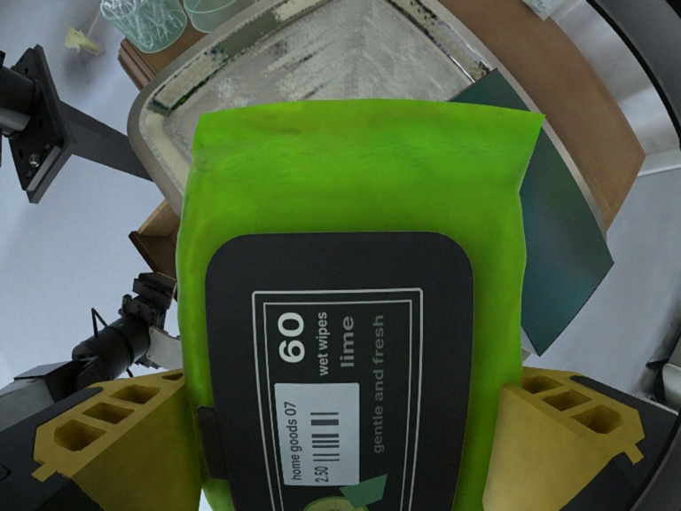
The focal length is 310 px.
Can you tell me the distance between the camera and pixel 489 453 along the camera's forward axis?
0.065 metres

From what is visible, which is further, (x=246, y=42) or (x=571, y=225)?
(x=246, y=42)

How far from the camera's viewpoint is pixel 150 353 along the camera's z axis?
0.338m

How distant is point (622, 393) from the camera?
0.149 feet

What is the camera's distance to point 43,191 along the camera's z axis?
0.196 meters

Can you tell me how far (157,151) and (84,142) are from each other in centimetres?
23.8

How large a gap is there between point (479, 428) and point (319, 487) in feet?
0.143

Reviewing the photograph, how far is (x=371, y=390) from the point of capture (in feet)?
0.205

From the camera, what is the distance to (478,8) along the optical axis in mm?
212

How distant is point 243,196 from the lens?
0.069 meters

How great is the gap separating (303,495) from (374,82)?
246 mm

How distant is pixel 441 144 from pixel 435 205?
2.4cm

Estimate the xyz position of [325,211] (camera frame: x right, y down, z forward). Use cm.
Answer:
(-0.3, -1.0, 6.9)

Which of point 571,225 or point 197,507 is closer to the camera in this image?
point 197,507

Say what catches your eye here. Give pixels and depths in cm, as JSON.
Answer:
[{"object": "pale yellow scoop", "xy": [74, 37], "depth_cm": 60.9}, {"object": "bright green wipes packet", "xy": [370, 324], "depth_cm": 6.3}]

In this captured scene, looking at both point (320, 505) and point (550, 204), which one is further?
point (550, 204)

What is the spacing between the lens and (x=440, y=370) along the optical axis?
0.063m

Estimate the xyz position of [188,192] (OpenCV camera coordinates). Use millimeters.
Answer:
(-39, -16, 71)
